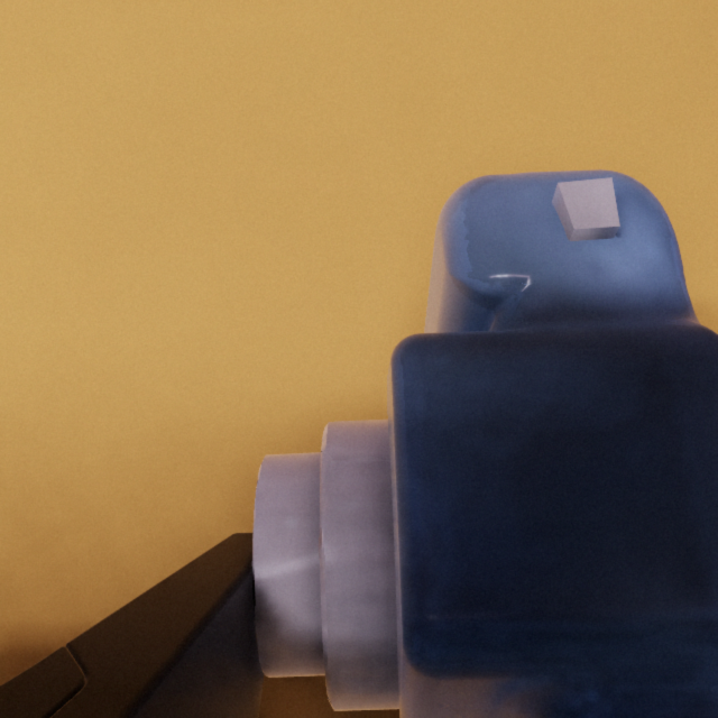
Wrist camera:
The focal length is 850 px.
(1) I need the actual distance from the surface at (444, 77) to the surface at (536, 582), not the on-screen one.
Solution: approximately 13.5 cm
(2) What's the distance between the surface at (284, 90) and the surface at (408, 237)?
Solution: approximately 4.4 cm
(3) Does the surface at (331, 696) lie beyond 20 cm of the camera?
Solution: no
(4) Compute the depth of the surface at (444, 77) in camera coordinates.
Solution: approximately 17.8 cm
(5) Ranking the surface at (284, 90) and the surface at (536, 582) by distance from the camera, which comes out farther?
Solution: the surface at (284, 90)
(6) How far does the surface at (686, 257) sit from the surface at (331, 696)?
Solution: approximately 11.0 cm
